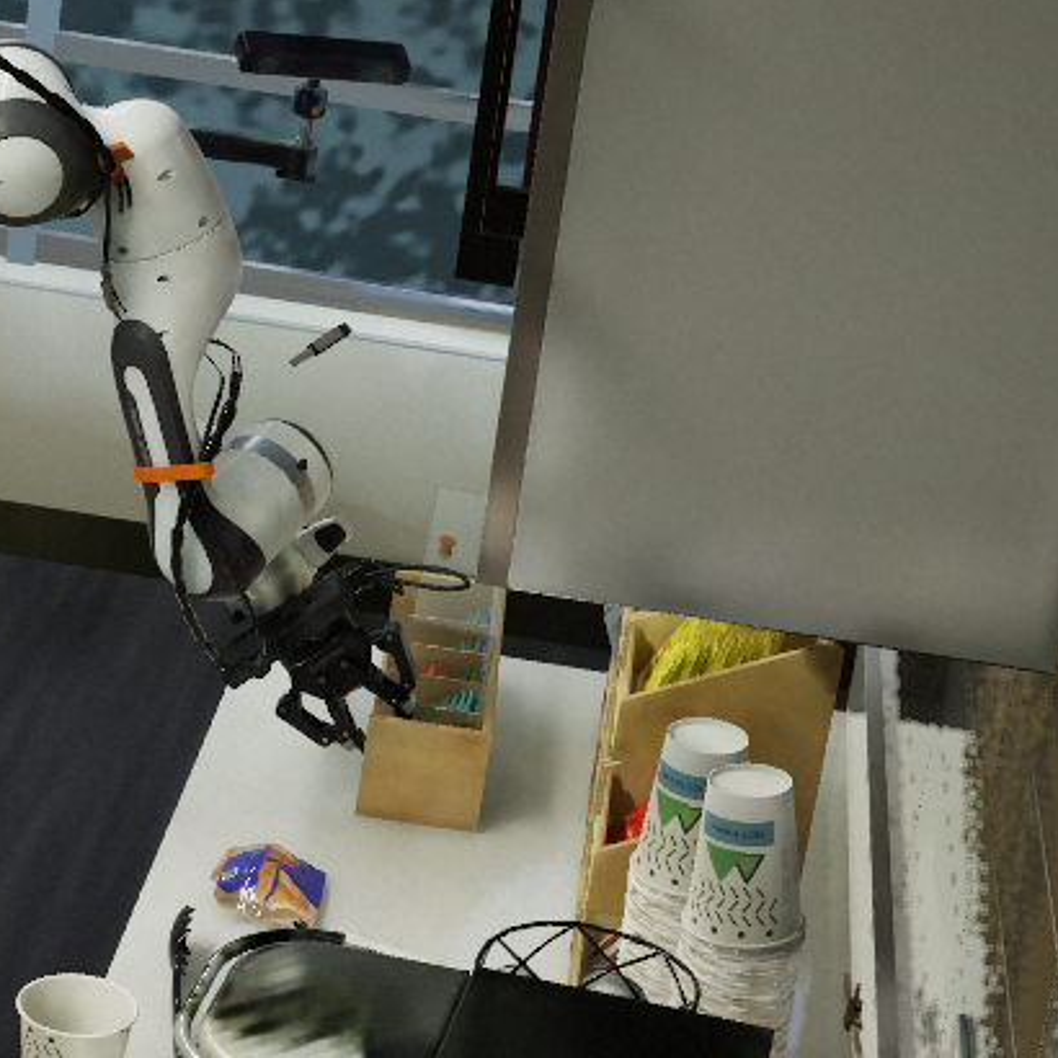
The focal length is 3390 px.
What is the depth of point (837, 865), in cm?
306.7
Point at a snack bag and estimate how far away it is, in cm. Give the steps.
Location: (298, 888)
Edges: (214, 869), (322, 896)
Span in pixels = √((322 − 214)² + (896 − 869)²) = 111 px
Real span ≈ 9.4 cm
Distance from the camera = focal length × real span / span in pixels = 3390 × 9.4 / 111 = 287.1 cm
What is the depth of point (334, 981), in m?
2.091
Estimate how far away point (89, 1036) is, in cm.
241.2
